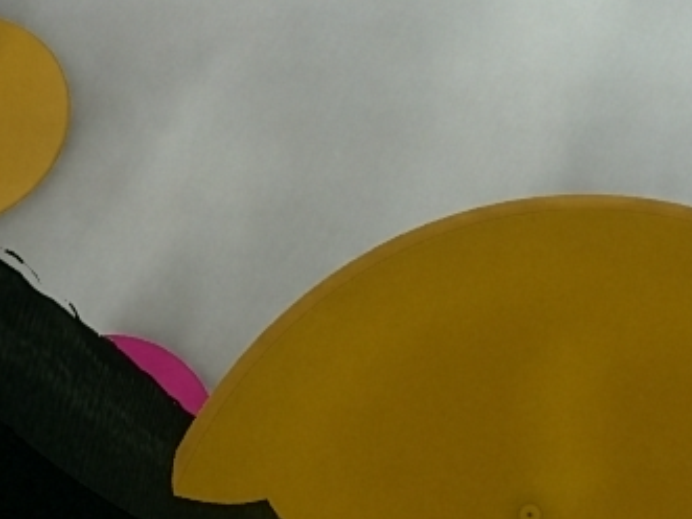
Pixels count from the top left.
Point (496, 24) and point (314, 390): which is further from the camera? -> Point (496, 24).
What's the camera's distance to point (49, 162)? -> Approximately 27.6 cm.
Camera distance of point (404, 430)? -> Approximately 14.1 cm.
